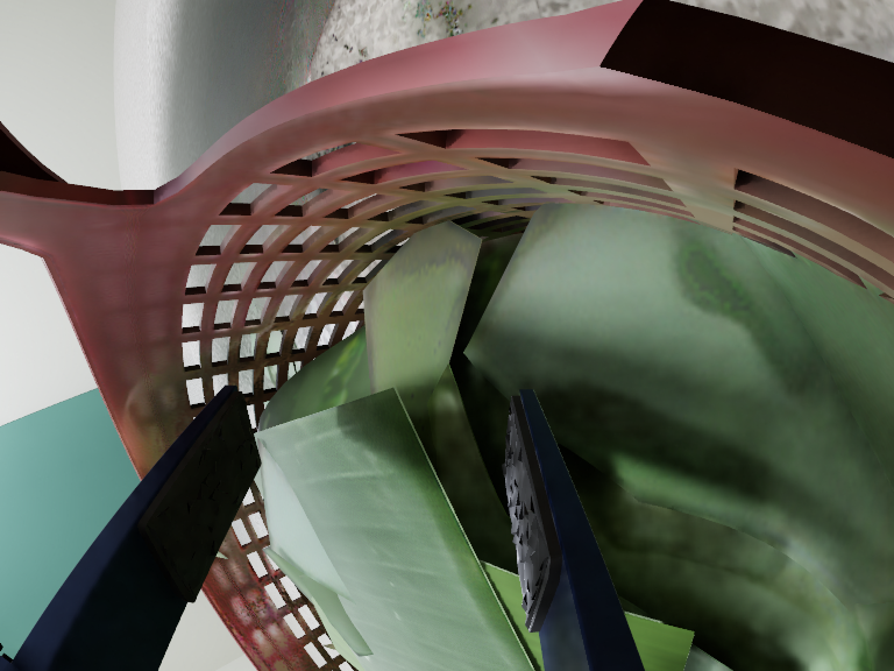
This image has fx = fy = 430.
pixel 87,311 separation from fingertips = 108 millimetres.
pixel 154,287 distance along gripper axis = 24 millimetres.
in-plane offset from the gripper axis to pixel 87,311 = Left: 103 millimetres, up: 31 millimetres.
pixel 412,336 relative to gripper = Right: 7 millimetres, up: 8 millimetres, forward: 46 millimetres.
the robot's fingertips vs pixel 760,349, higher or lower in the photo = Lower.
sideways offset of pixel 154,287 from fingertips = Left: 76 millimetres.
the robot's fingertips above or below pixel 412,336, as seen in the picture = Below.
